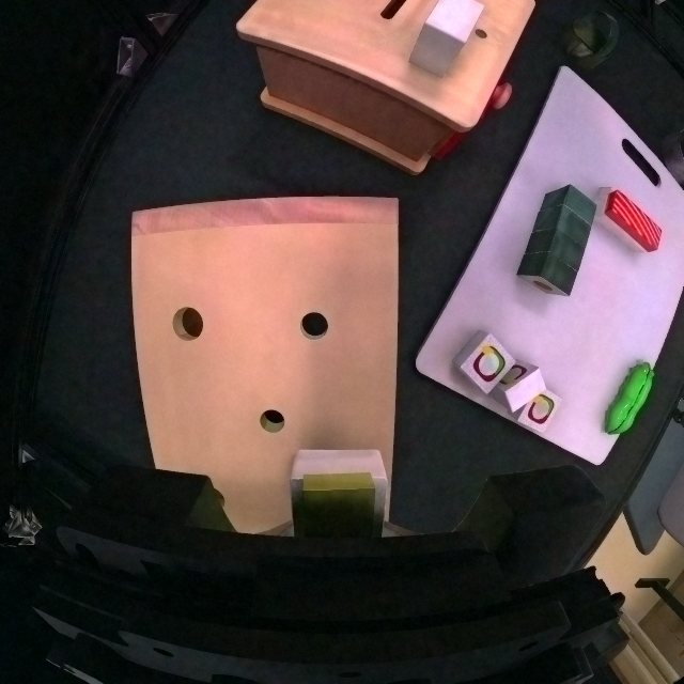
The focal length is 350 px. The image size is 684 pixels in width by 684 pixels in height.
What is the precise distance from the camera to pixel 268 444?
163 mm

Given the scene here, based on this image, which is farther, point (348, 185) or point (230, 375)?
point (348, 185)

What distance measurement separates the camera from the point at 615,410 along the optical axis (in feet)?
0.94

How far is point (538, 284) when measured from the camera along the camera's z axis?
26.3 cm

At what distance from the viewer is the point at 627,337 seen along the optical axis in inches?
11.41

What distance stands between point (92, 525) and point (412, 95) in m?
0.20

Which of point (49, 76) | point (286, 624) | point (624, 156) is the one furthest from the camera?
point (624, 156)

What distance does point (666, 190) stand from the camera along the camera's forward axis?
263mm

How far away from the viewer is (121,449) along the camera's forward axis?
293mm

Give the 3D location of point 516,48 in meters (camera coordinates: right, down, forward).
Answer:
(0.180, -0.302, 0.241)

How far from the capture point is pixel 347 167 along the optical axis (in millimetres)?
261

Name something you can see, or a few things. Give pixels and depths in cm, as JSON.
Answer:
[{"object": "dark green seaweed roll", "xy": [576, 203], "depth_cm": 22.8}]

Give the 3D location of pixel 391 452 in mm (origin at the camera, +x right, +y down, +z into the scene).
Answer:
(24, 54, 167)

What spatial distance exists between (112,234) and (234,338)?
0.695 feet

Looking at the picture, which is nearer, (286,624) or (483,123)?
(286,624)

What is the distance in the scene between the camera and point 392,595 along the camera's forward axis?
0.03 m

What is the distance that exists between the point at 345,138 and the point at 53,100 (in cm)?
24.7

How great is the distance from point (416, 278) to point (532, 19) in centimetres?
34.7
